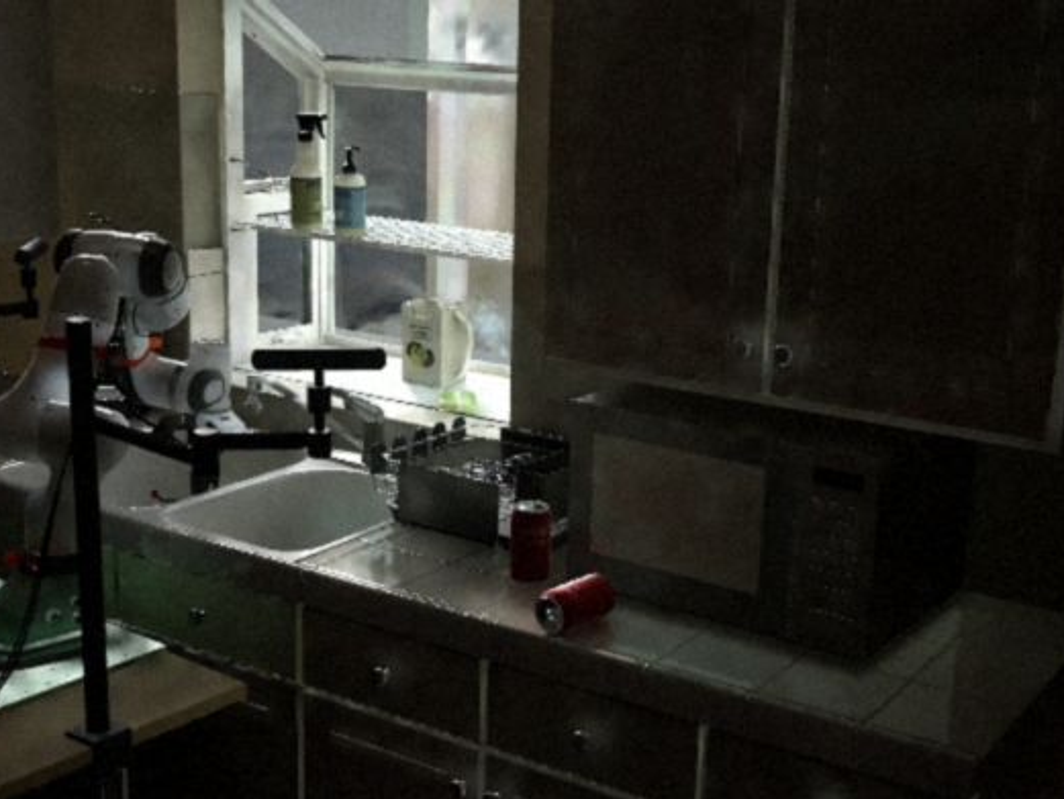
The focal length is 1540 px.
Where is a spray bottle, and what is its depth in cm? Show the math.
Position in the image: (309, 195)
Edges: (306, 141), (306, 230)
Apparent span = 230 − 141 = 89 px
Physical span ≈ 18.9 cm
Distance from the camera = focal length × physical span ÷ apparent span = 1540 × 18.9 ÷ 89 = 327.0 cm
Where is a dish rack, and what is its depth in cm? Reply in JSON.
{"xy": [470, 497], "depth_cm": 261.1}
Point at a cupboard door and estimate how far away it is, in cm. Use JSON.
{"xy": [644, 144], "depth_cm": 218.2}
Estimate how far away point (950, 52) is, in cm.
192.3
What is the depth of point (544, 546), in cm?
245.8
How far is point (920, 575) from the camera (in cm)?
230.7
